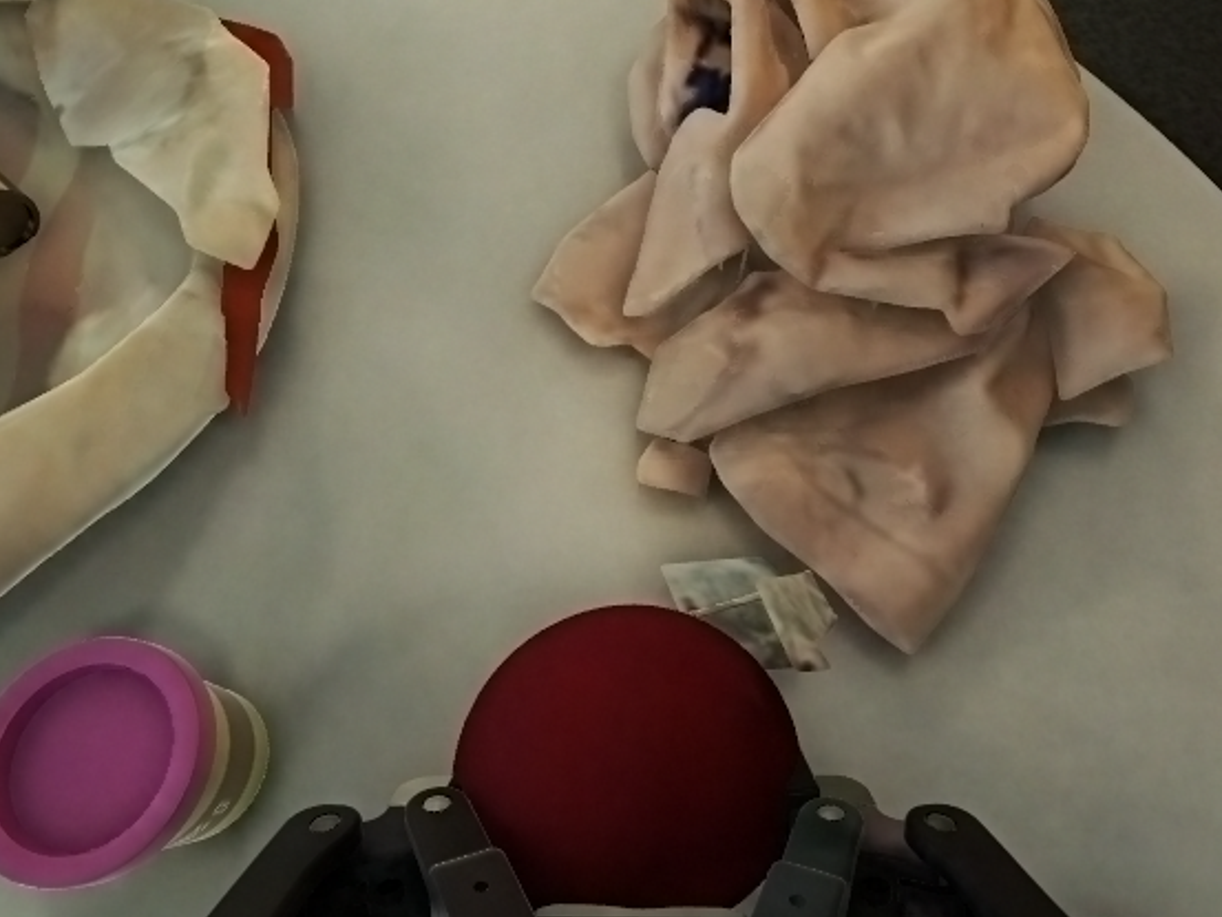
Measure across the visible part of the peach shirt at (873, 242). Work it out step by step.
Physical size ≈ 19.5 cm
Edge pixels: (628, 85), (1133, 410)
Size in pixels = √((1133 − 628)² + (410 − 85)²) = 601 px
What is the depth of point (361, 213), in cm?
30.2
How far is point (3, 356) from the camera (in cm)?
27.1
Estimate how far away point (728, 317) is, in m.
0.254
